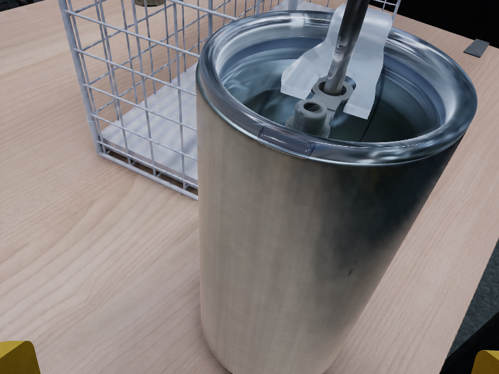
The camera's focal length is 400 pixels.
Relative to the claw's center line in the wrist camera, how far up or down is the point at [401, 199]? 2.4 centimetres up
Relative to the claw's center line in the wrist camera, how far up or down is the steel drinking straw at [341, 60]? 5.9 centimetres up
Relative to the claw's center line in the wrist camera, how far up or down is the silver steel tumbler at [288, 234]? 1.1 centimetres up
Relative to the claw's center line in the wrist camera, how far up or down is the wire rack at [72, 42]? 5.7 centimetres up
